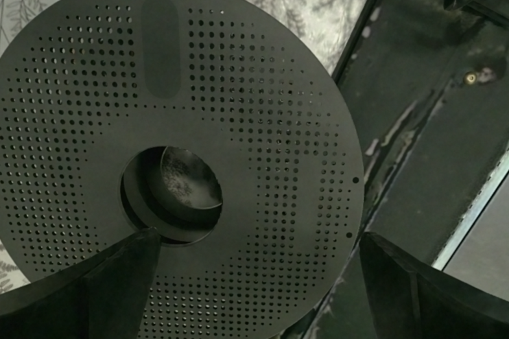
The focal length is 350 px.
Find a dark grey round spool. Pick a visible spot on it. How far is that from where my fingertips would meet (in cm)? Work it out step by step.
Where the fingertips would meet: at (259, 224), depth ≈ 14.1 cm
Dark grey round spool: at (187, 52), depth ≈ 15.8 cm
Ahead = object depth − fingertip depth = 15.8 − 14.1 = 1.7 cm
Right of the fingertips ≈ -3.4 cm
Down from the fingertips ≈ -7.8 cm
Total distance = √(ahead² + right² + down²) = √(1.7² + (-3.4)² + (-7.8)²) = 8.7 cm
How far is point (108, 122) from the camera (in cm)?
17.0
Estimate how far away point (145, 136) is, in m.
0.171
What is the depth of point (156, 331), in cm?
20.7
